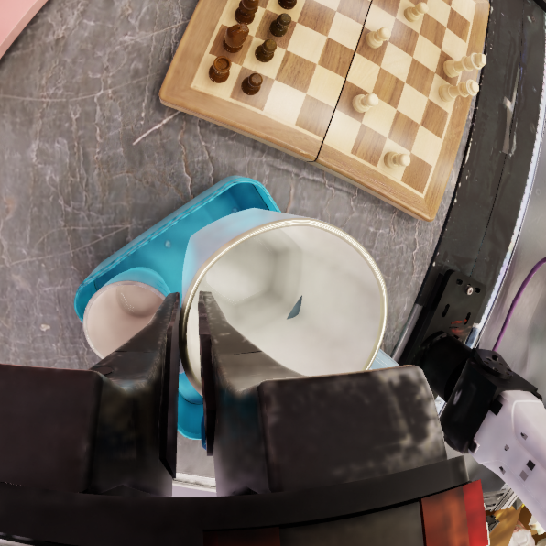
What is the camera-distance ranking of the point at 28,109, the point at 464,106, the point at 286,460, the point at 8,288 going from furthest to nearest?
1. the point at 464,106
2. the point at 8,288
3. the point at 28,109
4. the point at 286,460

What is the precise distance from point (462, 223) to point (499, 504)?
2.219 feet

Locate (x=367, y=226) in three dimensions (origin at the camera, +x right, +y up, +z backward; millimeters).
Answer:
(97, 46, -376)

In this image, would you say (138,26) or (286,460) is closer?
(286,460)

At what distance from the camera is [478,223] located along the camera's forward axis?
1.341ft

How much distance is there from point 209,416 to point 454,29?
43.3 centimetres

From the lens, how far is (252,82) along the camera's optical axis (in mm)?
264

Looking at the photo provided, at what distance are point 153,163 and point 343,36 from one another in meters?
0.211

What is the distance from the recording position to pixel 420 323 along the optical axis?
1.367 ft

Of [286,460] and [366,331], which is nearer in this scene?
[286,460]

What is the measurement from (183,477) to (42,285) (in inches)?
12.71

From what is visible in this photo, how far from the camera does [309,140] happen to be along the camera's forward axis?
0.312m

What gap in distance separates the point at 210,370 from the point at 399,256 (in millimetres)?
341

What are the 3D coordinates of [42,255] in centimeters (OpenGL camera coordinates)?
(-21.4, 1.7, -30.5)

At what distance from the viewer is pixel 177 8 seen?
27.8 centimetres

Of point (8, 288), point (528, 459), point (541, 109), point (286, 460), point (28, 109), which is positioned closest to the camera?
point (286, 460)

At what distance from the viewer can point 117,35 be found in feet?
0.891

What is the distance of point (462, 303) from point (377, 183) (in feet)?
0.595

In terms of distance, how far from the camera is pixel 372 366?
0.169 meters

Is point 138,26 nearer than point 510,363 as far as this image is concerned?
Yes

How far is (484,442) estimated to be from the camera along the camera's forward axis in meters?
0.261

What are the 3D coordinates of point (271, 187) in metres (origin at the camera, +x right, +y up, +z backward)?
(0.000, 0.079, -0.342)

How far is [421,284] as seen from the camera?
1.361 ft
